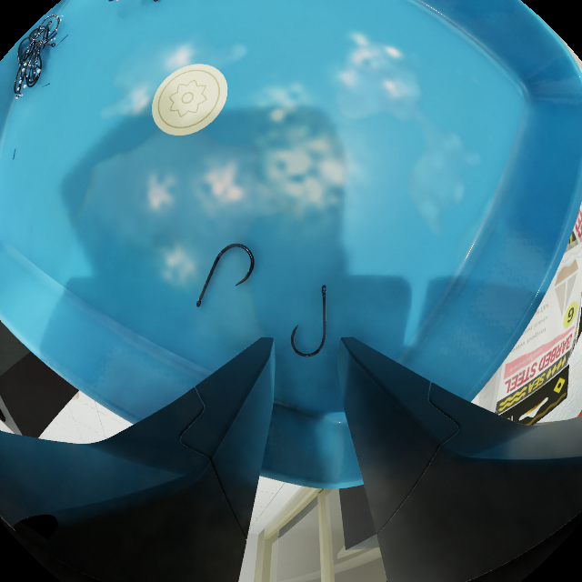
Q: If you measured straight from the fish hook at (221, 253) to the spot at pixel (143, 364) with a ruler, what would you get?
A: about 5.6 centimeters
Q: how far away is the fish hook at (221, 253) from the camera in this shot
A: about 7.8 centimeters
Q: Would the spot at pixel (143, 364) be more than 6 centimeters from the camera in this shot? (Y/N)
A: Y
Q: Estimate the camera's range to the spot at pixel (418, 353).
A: about 8.8 centimeters
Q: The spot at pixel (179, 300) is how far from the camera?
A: about 8.6 centimeters
